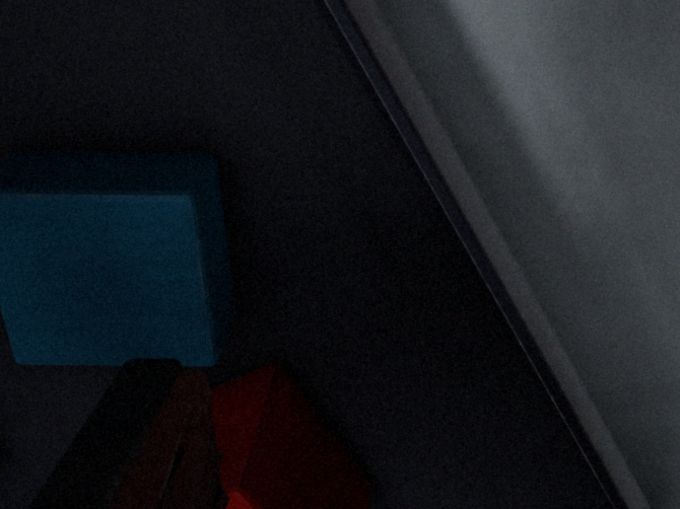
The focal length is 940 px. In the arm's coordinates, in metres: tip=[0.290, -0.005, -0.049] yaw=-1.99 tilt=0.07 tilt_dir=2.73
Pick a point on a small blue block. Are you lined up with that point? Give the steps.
Small blue block: at (154, 237)
Where the gripper would land: (469, 212)
Gap right in the picture ≈ -0.041 m
Gap up in the picture ≈ -0.001 m
Picture right, in the arm's axes = (cos(yaw), sin(yaw)) = (cos(-1.99), sin(-1.99)) = (-0.407, -0.913)
Picture up, in the arm's axes = (-sin(yaw), cos(yaw)) = (0.913, -0.407)
Move = gap right · picture right + gap up · picture up = -0.041 · (-0.407, -0.913) + (-0.001) · (0.913, -0.407) = (0.016, 0.038) m
Goal = tip + move = (0.290, -0.005) + (0.016, 0.038) = (0.306, 0.033) m
Length of the move = √(0.016² + 0.038²) = 0.041 m
Lined up (within 0.02 m)? 0.041 ≥ 0.02, so no
